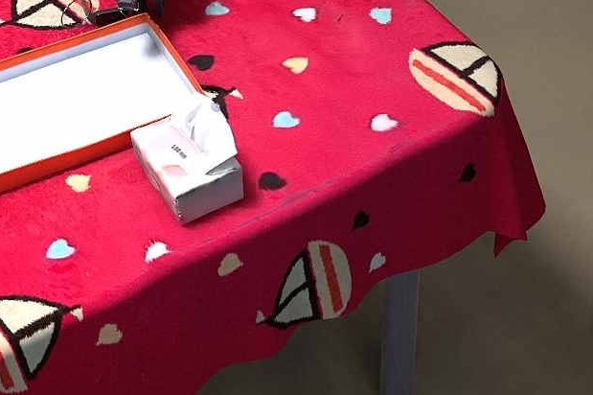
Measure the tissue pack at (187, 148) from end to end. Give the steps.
Physical size ≈ 12.4 cm
Opposite edges: (169, 116), (220, 207)
Size in the image = √((220 - 169)² + (207 - 116)²) = 104 px
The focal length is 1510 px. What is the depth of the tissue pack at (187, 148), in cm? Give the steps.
Distance = focal length × physical size / size in the image = 1510 × 12.4 / 104 = 180.0 cm
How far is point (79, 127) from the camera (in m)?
1.85
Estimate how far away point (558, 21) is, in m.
3.02
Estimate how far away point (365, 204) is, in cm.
180.2
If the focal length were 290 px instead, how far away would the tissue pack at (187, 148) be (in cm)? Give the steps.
Distance = focal length × physical size / size in the image = 290 × 12.4 / 104 = 34.6 cm
